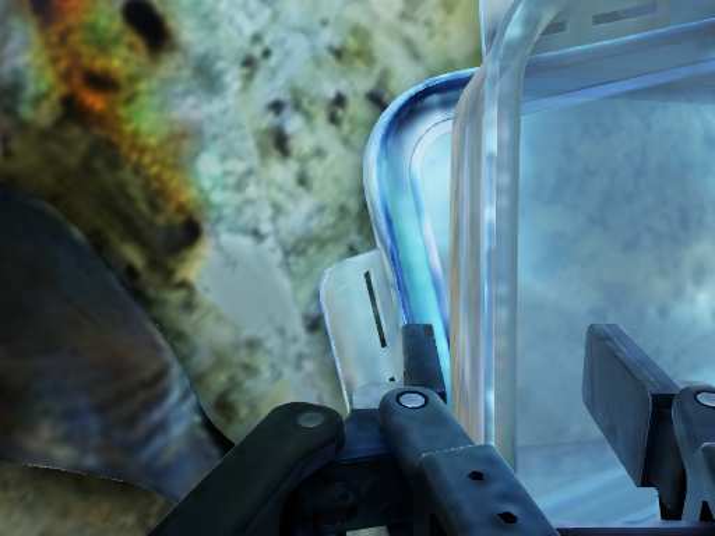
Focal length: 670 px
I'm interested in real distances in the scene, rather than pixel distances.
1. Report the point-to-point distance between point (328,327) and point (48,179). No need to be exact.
From point (328,327) to point (48,179) it is 0.09 m.
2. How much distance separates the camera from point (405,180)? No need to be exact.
The range from the camera to point (405,180) is 0.21 m.
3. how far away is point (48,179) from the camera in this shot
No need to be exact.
The camera is separated from point (48,179) by 0.19 m.
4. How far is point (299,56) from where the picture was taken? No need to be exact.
The distance from the camera to point (299,56) is 0.21 m.
